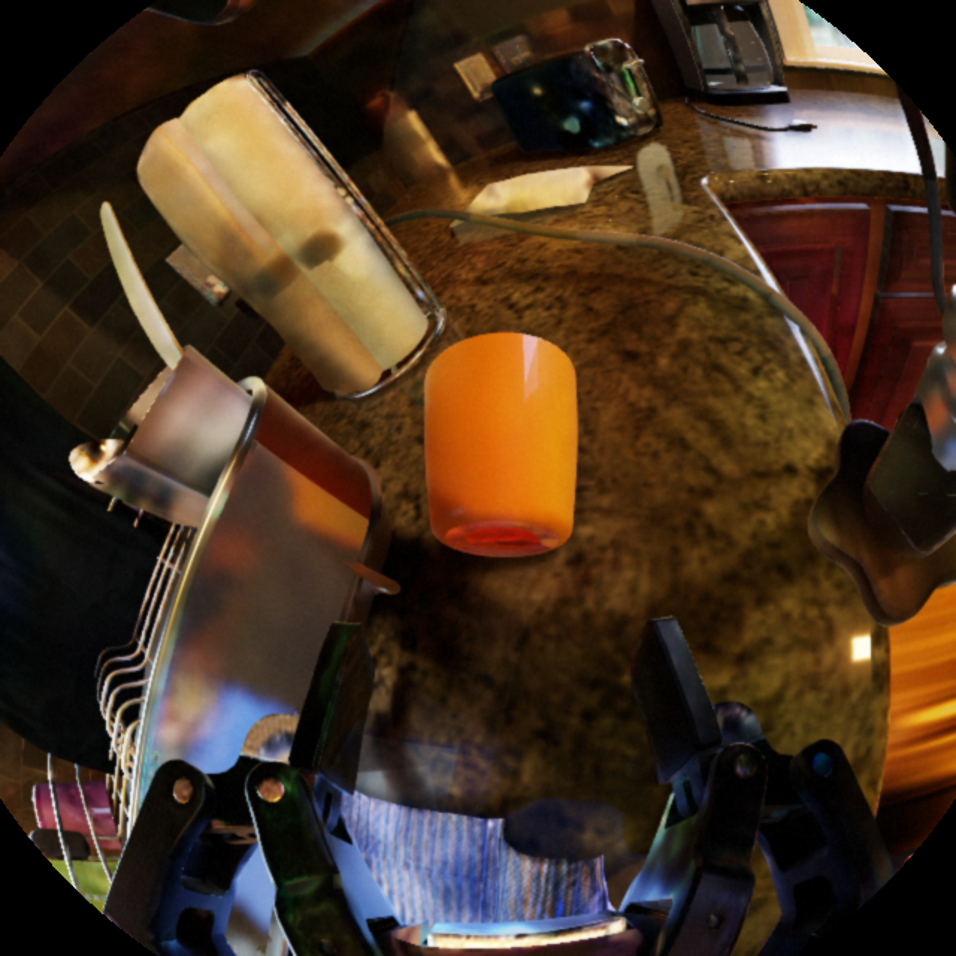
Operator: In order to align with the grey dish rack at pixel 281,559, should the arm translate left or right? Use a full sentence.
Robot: To bring the tool in line with the grey dish rack at pixel 281,559, nudge it left.
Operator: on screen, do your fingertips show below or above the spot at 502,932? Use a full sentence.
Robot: The fingertips appear above the spot at 502,932 in the shot.
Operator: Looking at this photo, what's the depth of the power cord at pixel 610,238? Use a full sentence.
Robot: Judging by eye, the power cord at pixel 610,238 is 0.233 m from the camera.
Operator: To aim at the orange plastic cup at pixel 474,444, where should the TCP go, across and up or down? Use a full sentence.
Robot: The alignment correction needed for the orange plastic cup at pixel 474,444 in the gripper frame is 0.008 m to the left and 0.022 m up.
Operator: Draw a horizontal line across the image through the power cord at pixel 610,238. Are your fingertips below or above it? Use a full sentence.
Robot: In the image, the fingertips are below the power cord at pixel 610,238.
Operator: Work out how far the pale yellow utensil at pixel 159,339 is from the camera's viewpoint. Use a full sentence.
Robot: Seen from the camera, the pale yellow utensil at pixel 159,339 lies at a depth of 0.116 m.
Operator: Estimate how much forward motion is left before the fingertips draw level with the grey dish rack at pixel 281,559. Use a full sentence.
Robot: The approach-axis offset between the TCP and the grey dish rack at pixel 281,559 is 0.029 m.
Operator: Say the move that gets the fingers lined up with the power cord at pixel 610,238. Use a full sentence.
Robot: Getting the TCP in line with the power cord at pixel 610,238 takes 0.086 m to the right and 0.115 m up.
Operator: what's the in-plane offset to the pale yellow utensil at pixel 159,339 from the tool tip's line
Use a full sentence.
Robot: You point straight at the pale yellow utensil at pixel 159,339 after moving 0.134 m to the left and 0.074 m up.
